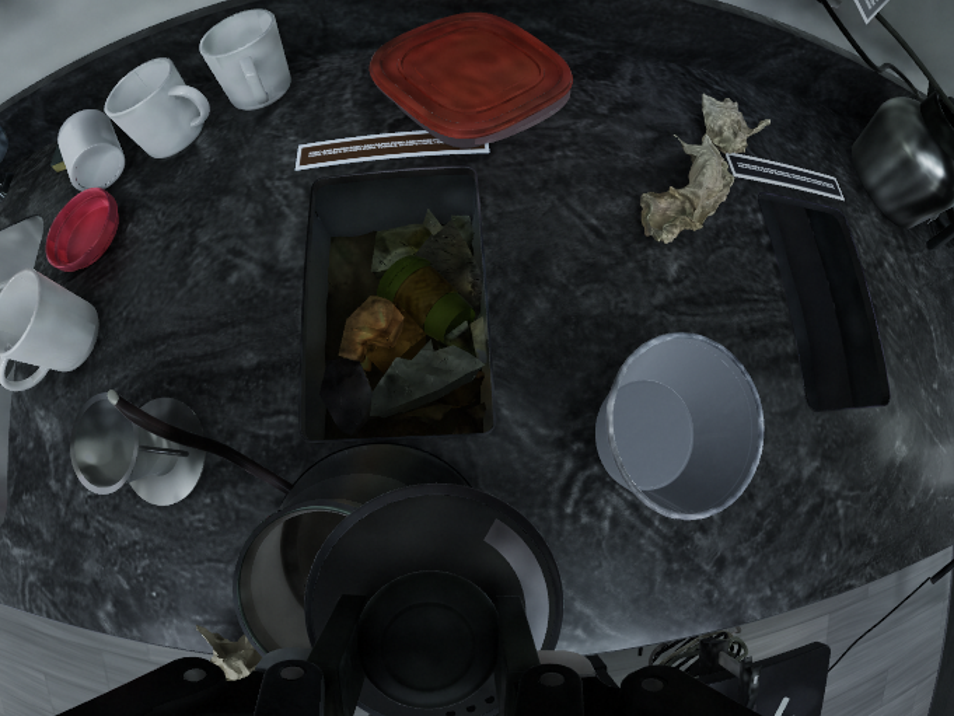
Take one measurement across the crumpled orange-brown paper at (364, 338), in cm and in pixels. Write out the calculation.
Physical size ≈ 8.7 cm
Edges: (346, 358), (394, 307)
Apparent size = √((394 − 346)² + (358 − 307)²) = 70 px
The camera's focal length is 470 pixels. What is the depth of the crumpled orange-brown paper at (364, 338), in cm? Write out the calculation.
Distance = focal length × physical size / apparent size = 470 × 8.7 / 70 = 58.4 cm
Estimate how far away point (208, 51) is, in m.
0.32
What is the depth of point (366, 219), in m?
0.65
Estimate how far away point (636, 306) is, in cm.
35.7
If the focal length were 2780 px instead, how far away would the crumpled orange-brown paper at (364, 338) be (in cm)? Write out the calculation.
Distance = focal length × physical size / apparent size = 2780 × 8.7 / 70 = 345.5 cm
